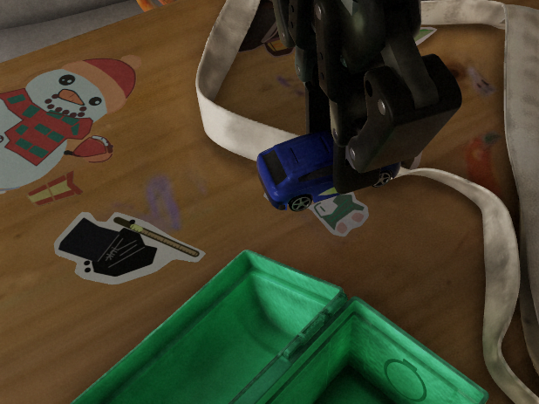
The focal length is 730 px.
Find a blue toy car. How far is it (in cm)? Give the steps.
Position in the image: (298, 174)
Endpoints: (290, 139), (311, 203)
Size in the image = √((311 − 290)² + (203 − 139)²) = 67 px
Actual size ≈ 3.2 cm
Depth = focal length × actual size ÷ size in the image = 730 × 3.2 ÷ 67 = 34.9 cm
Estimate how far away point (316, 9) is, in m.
0.264
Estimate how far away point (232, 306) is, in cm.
38.9
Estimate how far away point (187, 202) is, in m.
0.452
